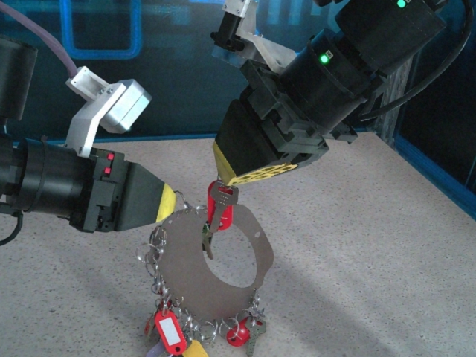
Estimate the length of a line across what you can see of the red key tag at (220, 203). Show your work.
True size ≈ 2.6 cm
Endpoints: (207, 203), (236, 203)
Size in pixels = 236 - 207 = 29 px
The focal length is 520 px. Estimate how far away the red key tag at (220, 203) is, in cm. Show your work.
Distance from the camera = focal length * true size / size in pixels = 520 * 2.6 / 29 = 46.6 cm
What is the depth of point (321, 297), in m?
0.652
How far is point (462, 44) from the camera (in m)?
0.324
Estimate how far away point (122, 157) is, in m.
0.416
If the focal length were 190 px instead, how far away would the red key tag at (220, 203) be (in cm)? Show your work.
Distance from the camera = focal length * true size / size in pixels = 190 * 2.6 / 29 = 17.0 cm
